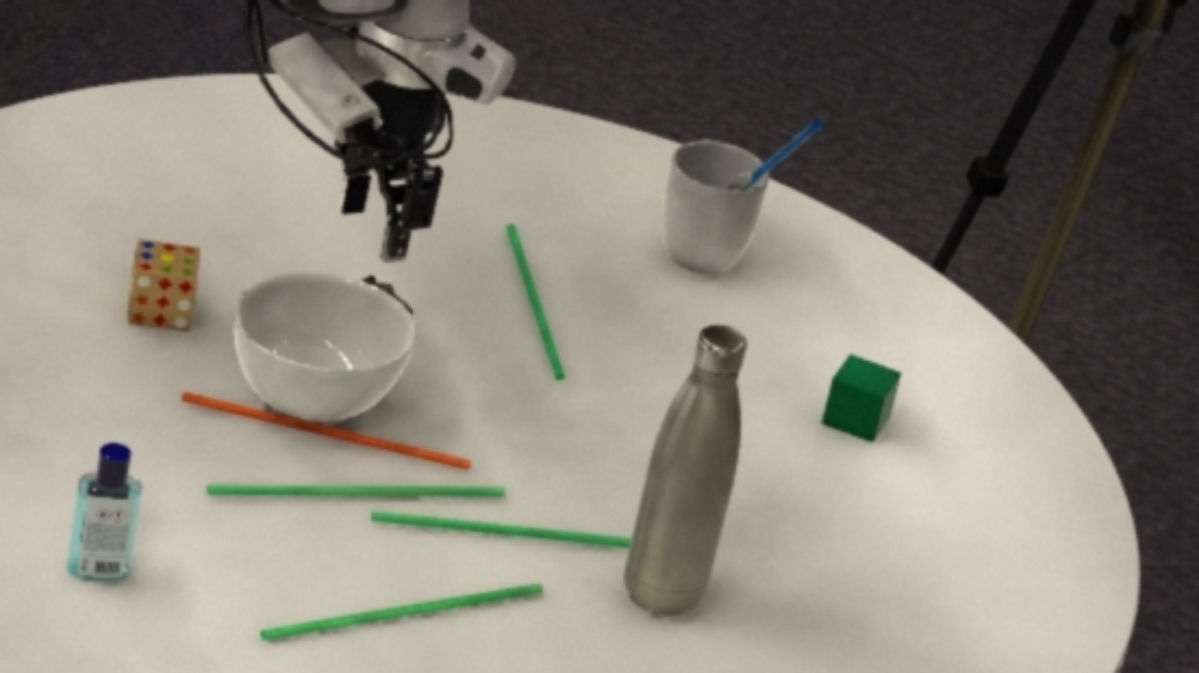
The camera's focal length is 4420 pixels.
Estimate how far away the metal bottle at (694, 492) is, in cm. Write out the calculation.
Real span ≈ 6.9 cm
Edges: (645, 480), (729, 501)
Apparent span = √((729 − 645)² + (501 − 480)²) = 87 px
Depth = focal length × real span ÷ apparent span = 4420 × 6.9 ÷ 87 = 350.6 cm
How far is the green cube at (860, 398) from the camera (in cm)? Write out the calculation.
Real span ≈ 6.7 cm
Edges: (849, 433), (873, 362)
Apparent span = √((873 − 849)² + (433 − 362)²) = 75 px
Depth = focal length × real span ÷ apparent span = 4420 × 6.7 ÷ 75 = 394.9 cm
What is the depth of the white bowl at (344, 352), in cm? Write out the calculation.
Real span ≈ 14.5 cm
Edges: (237, 349), (412, 349)
Apparent span = 412 − 237 = 175 px
Depth = focal length × real span ÷ apparent span = 4420 × 14.5 ÷ 175 = 366.2 cm
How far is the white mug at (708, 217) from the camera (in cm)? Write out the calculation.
Real span ≈ 12.3 cm
Edges: (697, 271), (725, 143)
Apparent span = √((725 − 697)² + (271 − 143)²) = 131 px
Depth = focal length × real span ÷ apparent span = 4420 × 12.3 ÷ 131 = 415.0 cm
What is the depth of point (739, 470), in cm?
377.1
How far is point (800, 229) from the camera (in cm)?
414.3
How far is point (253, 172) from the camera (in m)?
4.04
